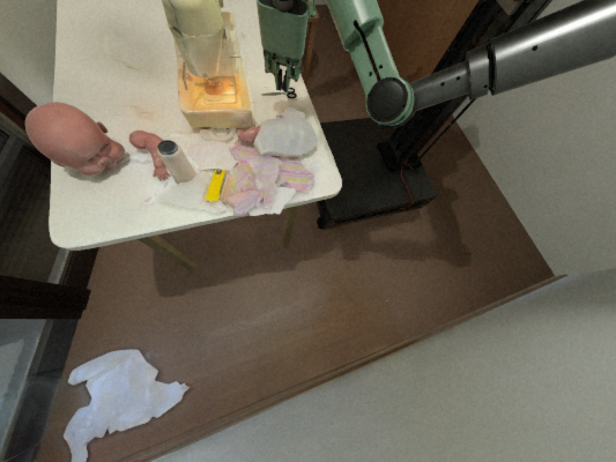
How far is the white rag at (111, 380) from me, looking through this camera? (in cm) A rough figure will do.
101
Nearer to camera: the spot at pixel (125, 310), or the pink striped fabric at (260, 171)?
pink striped fabric at (260, 171)
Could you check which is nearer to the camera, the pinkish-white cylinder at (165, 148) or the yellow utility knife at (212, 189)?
pinkish-white cylinder
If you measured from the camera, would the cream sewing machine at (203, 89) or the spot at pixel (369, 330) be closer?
cream sewing machine at (203, 89)
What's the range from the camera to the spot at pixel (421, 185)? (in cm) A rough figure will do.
118
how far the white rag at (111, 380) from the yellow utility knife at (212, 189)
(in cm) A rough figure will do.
103
